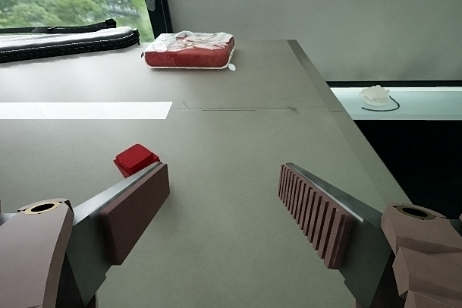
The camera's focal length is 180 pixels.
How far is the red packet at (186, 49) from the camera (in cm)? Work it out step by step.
Actual size ~ 20.0 cm
Edge pixels: (145, 48), (233, 51)
Size in the image = sqrt((233 - 145)**2 + (51 - 48)**2) = 88 px
Distance from the camera = focal length * actual size / size in the image = 180 * 20.0 / 88 = 40.9 cm
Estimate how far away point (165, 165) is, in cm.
10.1
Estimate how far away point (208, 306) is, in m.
0.13
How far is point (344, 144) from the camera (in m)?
0.24
